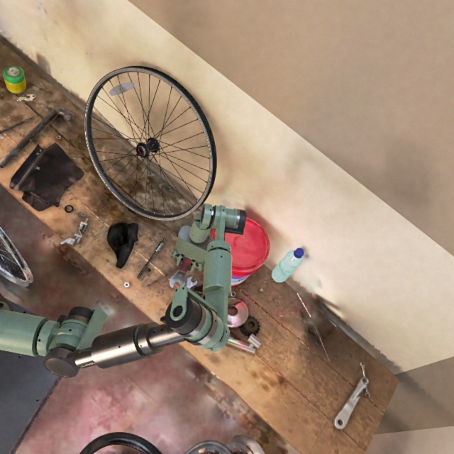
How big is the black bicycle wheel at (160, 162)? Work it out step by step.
Actual span ≈ 51.4 cm
Edge pixels: (114, 70), (187, 216)
Span in pixels = √((187 − 114)² + (216 − 70)²) = 163 px
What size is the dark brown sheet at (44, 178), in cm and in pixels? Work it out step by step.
Actual span ≈ 23.2 cm
Edge pixels: (26, 202), (65, 153)
Span in pixels = √((65 − 26)² + (202 − 153)²) = 63 px
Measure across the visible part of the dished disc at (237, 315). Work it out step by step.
Actual span ≈ 10.2 cm
Edge pixels: (237, 298), (237, 327)
Span in pixels = 327 − 298 = 29 px
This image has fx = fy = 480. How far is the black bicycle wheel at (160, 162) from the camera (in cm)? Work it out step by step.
Depth = focal length × actual span / span in pixels = 480 × 51.4 / 163 = 151.4 cm
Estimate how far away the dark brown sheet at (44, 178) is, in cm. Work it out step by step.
Depth = focal length × actual span / span in pixels = 480 × 23.2 / 63 = 176.8 cm
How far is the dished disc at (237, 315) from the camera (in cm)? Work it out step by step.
Depth = focal length × actual span / span in pixels = 480 × 10.2 / 29 = 168.8 cm
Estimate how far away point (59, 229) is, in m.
1.638
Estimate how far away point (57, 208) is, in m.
1.670
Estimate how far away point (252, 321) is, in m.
1.618
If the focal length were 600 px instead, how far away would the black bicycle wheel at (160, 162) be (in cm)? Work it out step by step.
Depth = focal length × actual span / span in pixels = 600 × 51.4 / 163 = 189.2 cm
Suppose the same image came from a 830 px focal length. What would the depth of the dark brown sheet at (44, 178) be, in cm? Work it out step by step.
Depth = focal length × actual span / span in pixels = 830 × 23.2 / 63 = 305.7 cm
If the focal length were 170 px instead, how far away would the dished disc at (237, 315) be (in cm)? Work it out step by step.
Depth = focal length × actual span / span in pixels = 170 × 10.2 / 29 = 59.8 cm
